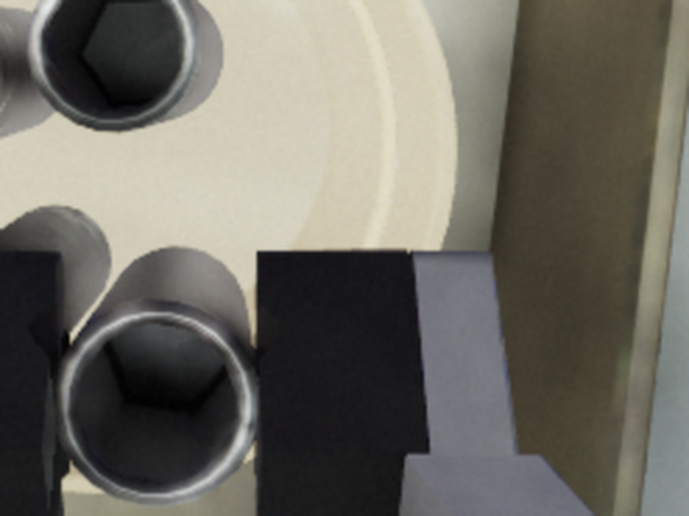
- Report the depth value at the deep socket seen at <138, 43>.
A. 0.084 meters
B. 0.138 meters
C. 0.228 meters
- C
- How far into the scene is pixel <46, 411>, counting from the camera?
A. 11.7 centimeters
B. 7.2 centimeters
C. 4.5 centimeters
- A
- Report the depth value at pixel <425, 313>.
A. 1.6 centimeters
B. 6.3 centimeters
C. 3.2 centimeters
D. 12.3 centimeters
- D
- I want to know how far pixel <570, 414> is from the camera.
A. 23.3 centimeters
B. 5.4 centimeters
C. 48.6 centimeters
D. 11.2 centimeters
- A
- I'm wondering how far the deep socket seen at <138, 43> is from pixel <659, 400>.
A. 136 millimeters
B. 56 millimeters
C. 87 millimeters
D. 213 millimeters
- C
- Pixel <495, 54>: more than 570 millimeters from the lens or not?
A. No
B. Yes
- A
